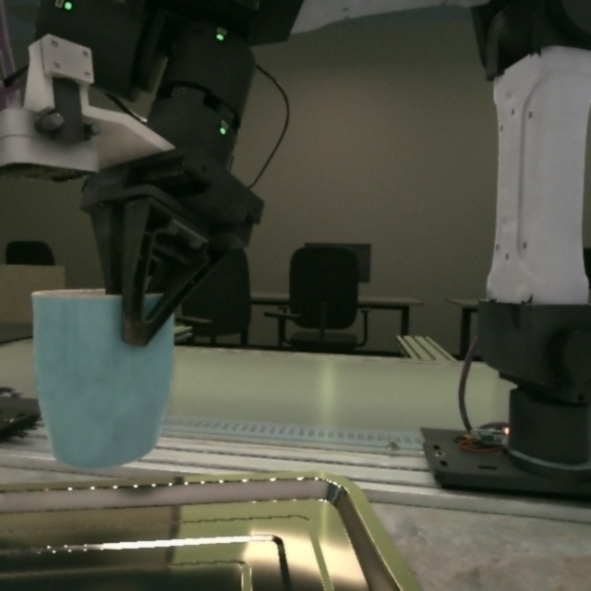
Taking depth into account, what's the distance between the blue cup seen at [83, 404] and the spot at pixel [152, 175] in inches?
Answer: ~5.2 inches.
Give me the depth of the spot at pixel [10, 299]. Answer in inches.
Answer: ~67.2 inches.
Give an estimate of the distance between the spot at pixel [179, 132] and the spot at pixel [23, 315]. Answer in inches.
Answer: ~72.5 inches.
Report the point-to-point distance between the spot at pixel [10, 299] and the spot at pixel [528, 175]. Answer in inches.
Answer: ~74.3 inches.
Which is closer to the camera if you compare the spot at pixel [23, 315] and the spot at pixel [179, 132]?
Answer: The spot at pixel [179, 132].
